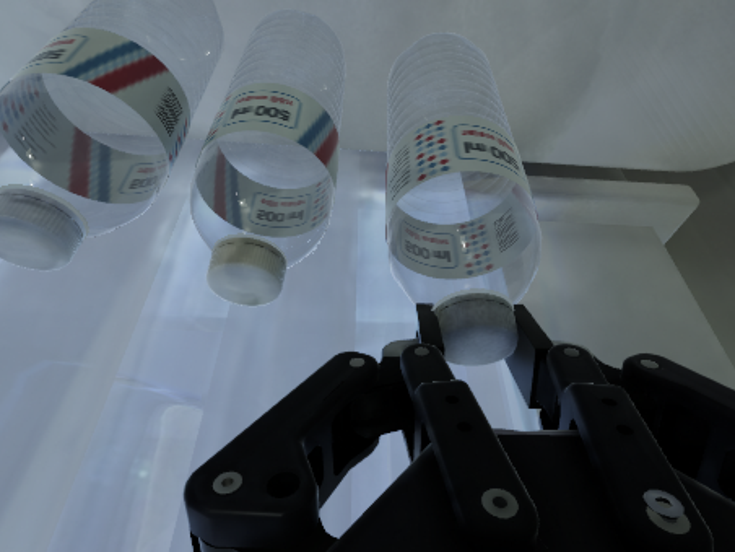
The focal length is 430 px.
Prompt: From this vantage point, how far off is the spot at pixel 625,477?
Response: Around 7.1 cm.

Prompt: how far away is the spot at pixel 625,477 from the water bottle near 480,204
Response: Around 9.9 cm.

Prompt: What is the distance between the camera and the spot at pixel 234,122?
Response: Around 18.5 cm.

Prompt: Which is further off, the water bottle near 480,204 or the spot at pixel 262,530?
Response: The water bottle near 480,204.

Prompt: Taking 13 cm as the threshold, is the spot at pixel 210,473 beyond it from the camera? Write 1 for yes and 0 for no.
Response: 0

Prompt: What depth would a depth sensor at the camera report for the spot at pixel 277,127?
Response: Around 18.4 cm.

Prompt: How far back from the lens is the spot at pixel 680,74?
Response: Around 29.7 cm.

